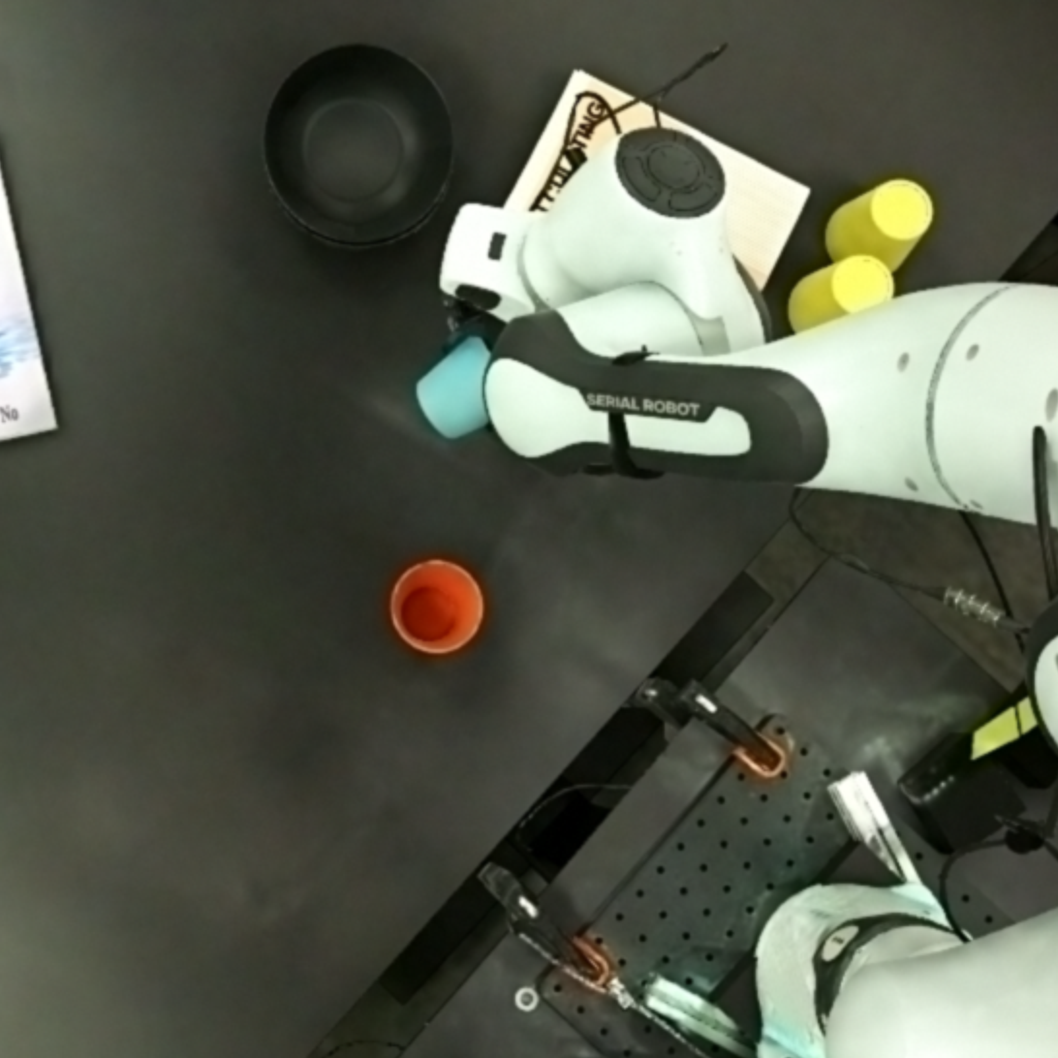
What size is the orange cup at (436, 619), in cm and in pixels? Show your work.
Actual size ~ 7.9 cm
Opposite edges: (436, 560), (436, 653)
Size in the image = 653 - 560 = 93 px
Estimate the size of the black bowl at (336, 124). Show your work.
Actual size ~ 17.1 cm
Opposite edges: (358, 42), (358, 242)
Size in the image = 242 - 42 = 200 px
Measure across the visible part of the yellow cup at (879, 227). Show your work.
Actual size ~ 6.8 cm
Opposite edges: (852, 200), (906, 254)
Size in the image = sqrt((906 - 852)**2 + (254 - 200)**2) = 76 px
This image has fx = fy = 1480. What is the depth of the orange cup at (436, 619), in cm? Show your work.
Depth = focal length * actual size / size in the image = 1480 * 7.9 / 93 = 125.7 cm
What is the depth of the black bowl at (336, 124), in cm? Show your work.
Depth = focal length * actual size / size in the image = 1480 * 17.1 / 200 = 126.5 cm
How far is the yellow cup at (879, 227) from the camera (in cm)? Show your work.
Depth = focal length * actual size / size in the image = 1480 * 6.8 / 76 = 132.4 cm
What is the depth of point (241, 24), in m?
1.395
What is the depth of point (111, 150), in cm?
137.7
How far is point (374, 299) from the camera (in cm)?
136.6
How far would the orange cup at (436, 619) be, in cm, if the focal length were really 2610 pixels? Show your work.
Depth = focal length * actual size / size in the image = 2610 * 7.9 / 93 = 221.7 cm
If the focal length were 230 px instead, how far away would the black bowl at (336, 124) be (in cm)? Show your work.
Depth = focal length * actual size / size in the image = 230 * 17.1 / 200 = 19.7 cm
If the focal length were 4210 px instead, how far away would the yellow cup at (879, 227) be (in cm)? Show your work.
Depth = focal length * actual size / size in the image = 4210 * 6.8 / 76 = 376.7 cm
